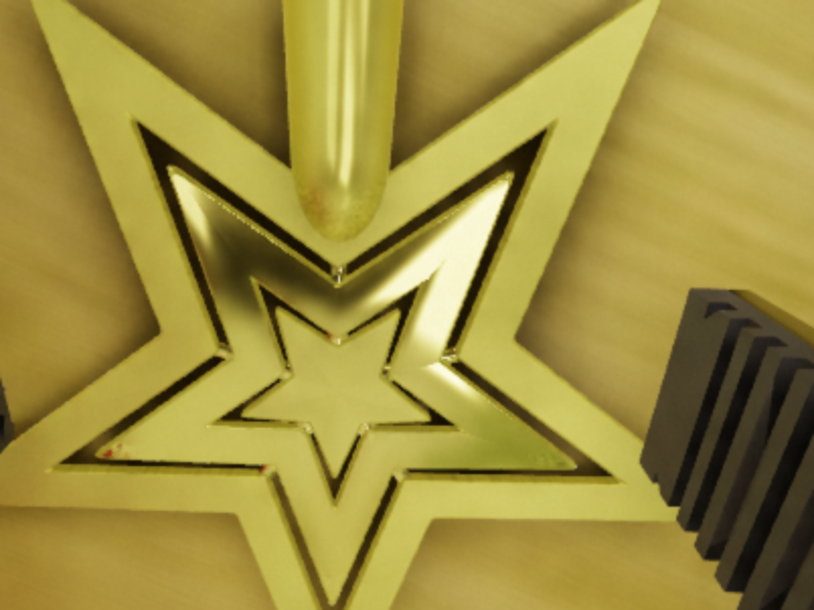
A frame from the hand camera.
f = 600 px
**Please give the horizontal and the vertical move that line up the jaws with the spot at <426, 11>.**
1.4 centimetres right; 4.0 centimetres up

**Is the fingertip distance to the gold star ornament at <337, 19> shorter than 3.8 centimetres? Write 1 for yes and 0 for no.**
0

**Tell the distance of the fingers tips to the spot at <679, 61>.**
8.1 centimetres

**Does the spot at <53, 461> appear on the right-hand side relative to the gripper? Write 1 for yes and 0 for no.**
0

**How far forward along the approach axis does the spot at <53, 461> sit relative to the gripper's fingertips?**
2.6 centimetres

